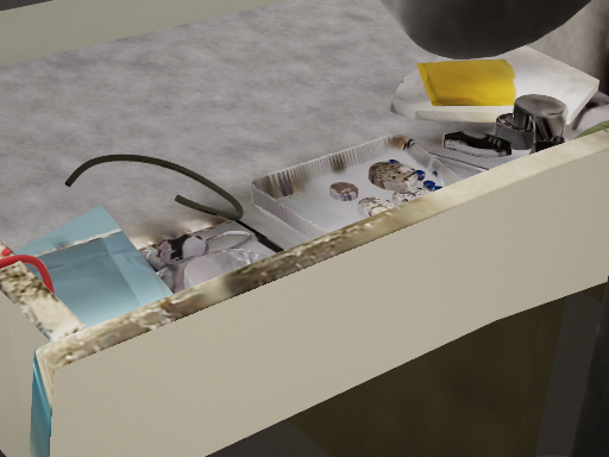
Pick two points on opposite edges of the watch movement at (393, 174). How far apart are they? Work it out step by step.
Physical size ≈ 4.0 cm
Opposite edges: (368, 174), (425, 174)
Apparent size = 425 − 368 = 57 px
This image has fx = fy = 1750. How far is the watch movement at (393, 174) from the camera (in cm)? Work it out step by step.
Depth = focal length × physical size / apparent size = 1750 × 4.0 / 57 = 122.8 cm
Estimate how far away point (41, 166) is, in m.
1.169
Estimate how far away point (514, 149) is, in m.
1.255
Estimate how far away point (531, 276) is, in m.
1.088
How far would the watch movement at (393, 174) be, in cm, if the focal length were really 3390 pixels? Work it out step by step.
Depth = focal length × physical size / apparent size = 3390 × 4.0 / 57 = 237.9 cm
